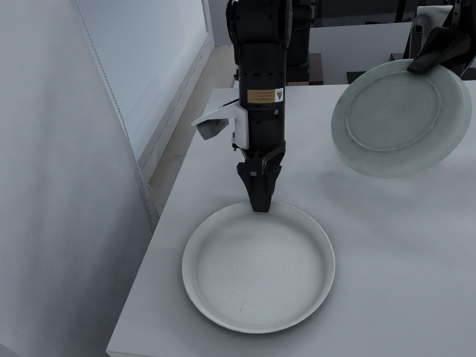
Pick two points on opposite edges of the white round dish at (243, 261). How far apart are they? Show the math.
Actual size: about 18.5 cm
Edges: (181, 267), (335, 267)
Apparent size = 335 - 181 = 154 px
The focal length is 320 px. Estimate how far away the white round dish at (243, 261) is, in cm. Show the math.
Depth = focal length * actual size / apparent size = 320 * 18.5 / 154 = 38.4 cm
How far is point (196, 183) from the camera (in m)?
0.534
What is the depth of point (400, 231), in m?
0.421
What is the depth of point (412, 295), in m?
0.358
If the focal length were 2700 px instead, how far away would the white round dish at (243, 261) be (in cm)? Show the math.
Depth = focal length * actual size / apparent size = 2700 * 18.5 / 154 = 324.4 cm
